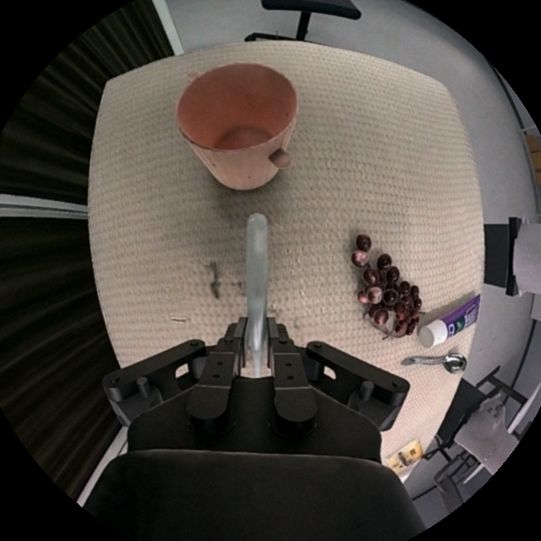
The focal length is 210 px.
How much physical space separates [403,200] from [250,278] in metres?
0.21

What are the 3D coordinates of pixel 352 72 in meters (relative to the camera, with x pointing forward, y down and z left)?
(0.179, -0.274, -0.113)

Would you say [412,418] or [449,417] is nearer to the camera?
[412,418]

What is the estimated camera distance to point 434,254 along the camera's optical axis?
219 millimetres

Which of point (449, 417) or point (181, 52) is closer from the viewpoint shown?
point (449, 417)

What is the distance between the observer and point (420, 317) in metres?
0.23

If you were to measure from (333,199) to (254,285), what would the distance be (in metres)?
0.13

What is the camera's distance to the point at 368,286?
7.80 inches

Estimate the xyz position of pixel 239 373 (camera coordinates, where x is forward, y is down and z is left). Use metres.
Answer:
(0.108, 0.058, 0.018)

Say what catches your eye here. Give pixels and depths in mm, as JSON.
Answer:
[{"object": "toothpaste tube", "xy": [461, 315], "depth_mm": 205}, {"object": "yellow razor package", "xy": [401, 456], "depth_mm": 270}, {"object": "silver spoon", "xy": [449, 363], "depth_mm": 240}, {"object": "pink container", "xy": [246, 132], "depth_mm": 185}, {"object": "thin pale stick", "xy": [256, 281], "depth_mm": 143}]

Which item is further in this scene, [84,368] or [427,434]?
[427,434]

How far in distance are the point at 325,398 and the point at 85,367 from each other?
0.43 m

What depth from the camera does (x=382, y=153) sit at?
19.8cm

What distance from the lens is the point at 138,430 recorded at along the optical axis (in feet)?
0.14

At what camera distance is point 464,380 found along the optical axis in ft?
1.35

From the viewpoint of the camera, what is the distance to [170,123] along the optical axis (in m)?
0.18

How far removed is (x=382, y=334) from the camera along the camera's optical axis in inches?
8.98

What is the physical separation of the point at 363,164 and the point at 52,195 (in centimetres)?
55.3
